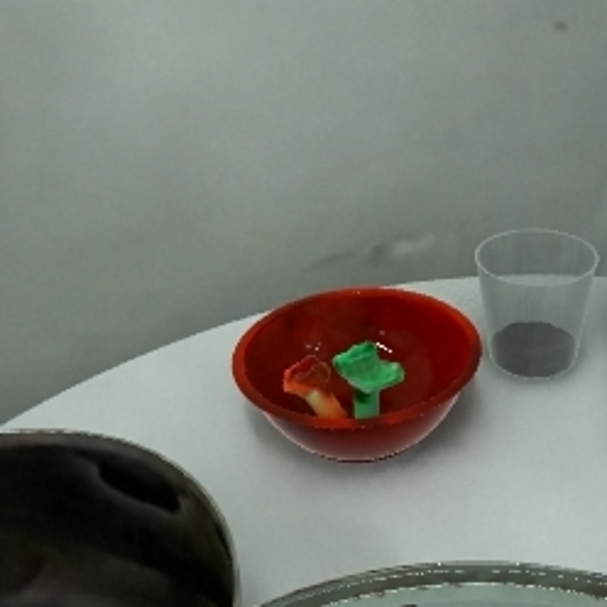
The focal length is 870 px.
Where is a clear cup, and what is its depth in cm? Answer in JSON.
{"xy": [522, 297], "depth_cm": 59.6}
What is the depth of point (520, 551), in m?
0.493
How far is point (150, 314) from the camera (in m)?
0.900
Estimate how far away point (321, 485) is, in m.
0.545
